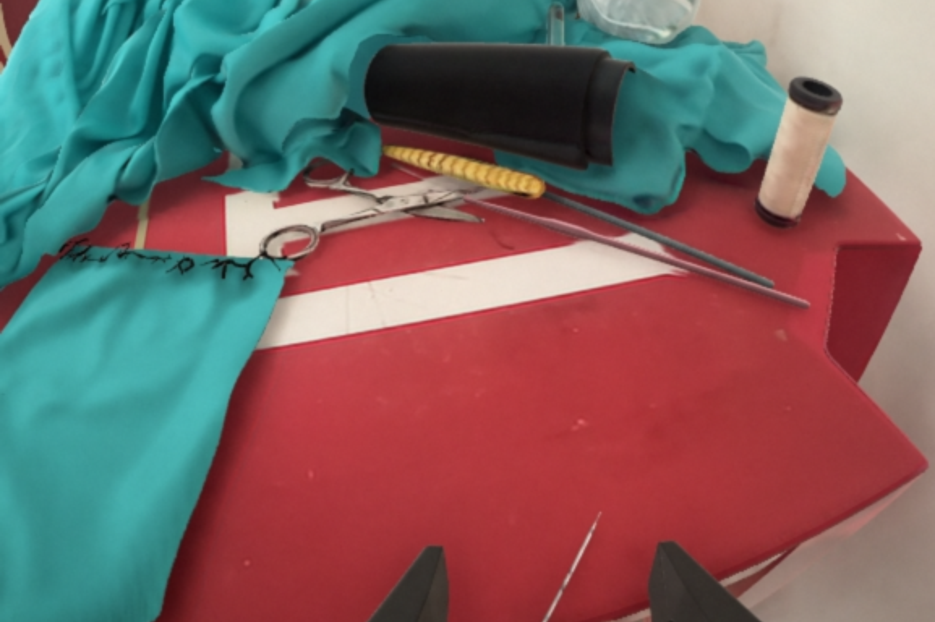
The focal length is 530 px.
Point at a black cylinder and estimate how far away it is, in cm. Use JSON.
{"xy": [493, 102], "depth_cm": 18.5}
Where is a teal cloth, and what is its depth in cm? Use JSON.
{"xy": [342, 133], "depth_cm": 21.7}
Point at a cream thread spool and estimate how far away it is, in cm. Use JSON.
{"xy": [796, 148], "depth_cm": 16.8}
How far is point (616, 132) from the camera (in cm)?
18.3
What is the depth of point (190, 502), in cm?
11.0
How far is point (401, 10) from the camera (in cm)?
21.0
